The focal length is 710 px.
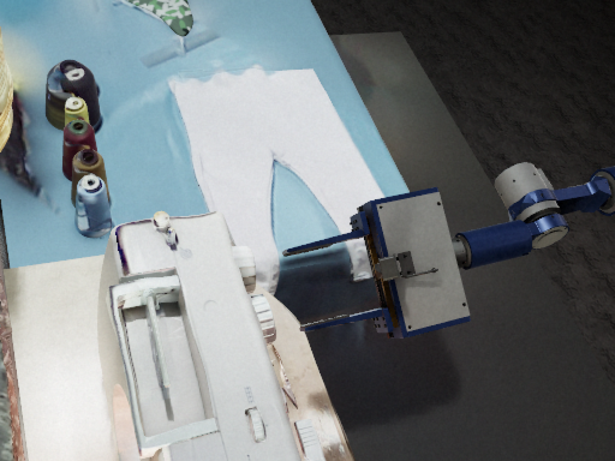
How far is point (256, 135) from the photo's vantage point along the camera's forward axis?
4.362 feet

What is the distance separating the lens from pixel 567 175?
2385 millimetres

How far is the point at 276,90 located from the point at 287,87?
2.7 cm

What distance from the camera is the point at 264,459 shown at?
0.559m

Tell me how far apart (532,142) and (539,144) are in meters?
0.026

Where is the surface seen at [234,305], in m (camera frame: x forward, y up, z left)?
(0.636, -0.067, 0.065)

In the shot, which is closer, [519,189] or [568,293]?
[519,189]

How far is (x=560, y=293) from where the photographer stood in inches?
81.65

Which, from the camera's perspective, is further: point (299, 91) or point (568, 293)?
point (568, 293)

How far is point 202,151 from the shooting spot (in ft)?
4.188

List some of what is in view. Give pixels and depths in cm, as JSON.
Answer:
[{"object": "light blue thread cone", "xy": [85, 223], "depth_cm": 109.7}, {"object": "white sewing machine", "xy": [215, 379], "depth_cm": 58.8}]

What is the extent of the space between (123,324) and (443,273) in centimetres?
35.1

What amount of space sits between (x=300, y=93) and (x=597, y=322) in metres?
1.181

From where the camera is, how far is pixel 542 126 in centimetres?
251.0

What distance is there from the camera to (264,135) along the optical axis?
1334mm

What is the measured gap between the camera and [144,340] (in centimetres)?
62.8

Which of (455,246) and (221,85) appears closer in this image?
(455,246)

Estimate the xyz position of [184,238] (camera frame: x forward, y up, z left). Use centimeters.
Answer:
(66.7, -0.7, 11.6)
